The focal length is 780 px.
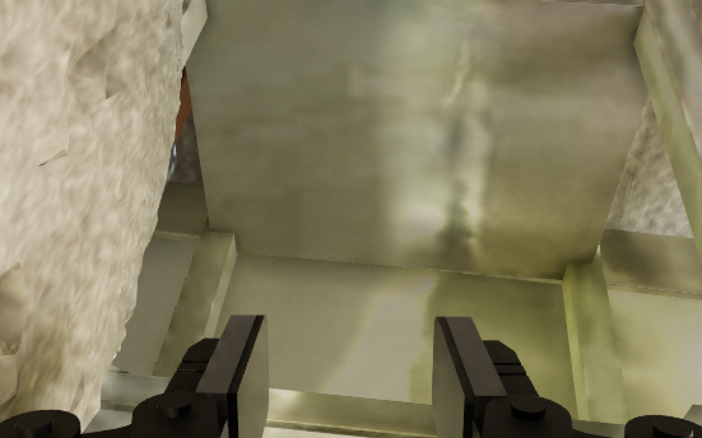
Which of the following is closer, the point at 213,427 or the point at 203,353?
the point at 213,427

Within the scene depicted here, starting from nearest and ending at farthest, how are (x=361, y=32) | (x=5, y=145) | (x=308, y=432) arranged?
(x=5, y=145), (x=308, y=432), (x=361, y=32)

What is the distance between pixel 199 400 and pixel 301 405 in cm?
17.8

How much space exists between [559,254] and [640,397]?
0.136m

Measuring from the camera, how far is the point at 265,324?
153 millimetres

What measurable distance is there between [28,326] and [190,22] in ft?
1.319

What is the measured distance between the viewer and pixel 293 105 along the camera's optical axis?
598mm

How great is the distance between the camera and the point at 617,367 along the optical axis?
1.970ft

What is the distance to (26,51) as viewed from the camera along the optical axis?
0.433 feet

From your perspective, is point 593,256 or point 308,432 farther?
point 593,256

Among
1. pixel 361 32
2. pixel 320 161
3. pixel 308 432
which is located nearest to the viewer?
pixel 308 432

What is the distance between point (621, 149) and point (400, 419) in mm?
385

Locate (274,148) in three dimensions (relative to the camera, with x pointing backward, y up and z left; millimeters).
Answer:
(-629, 57, 62)

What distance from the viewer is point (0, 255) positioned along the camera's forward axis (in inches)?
5.11

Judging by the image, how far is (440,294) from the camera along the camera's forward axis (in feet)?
2.386

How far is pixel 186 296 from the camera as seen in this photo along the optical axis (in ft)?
2.117

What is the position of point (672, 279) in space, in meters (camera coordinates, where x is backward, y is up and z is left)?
(-0.747, -0.058, -0.305)

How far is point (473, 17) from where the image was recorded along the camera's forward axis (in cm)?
53.3

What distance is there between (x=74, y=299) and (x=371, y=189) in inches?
19.43

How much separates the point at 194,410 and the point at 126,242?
0.293 feet

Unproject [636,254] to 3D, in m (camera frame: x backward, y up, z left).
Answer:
(-0.769, -0.034, -0.280)

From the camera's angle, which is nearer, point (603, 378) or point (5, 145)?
point (5, 145)

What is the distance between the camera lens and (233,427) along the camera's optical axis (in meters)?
0.121
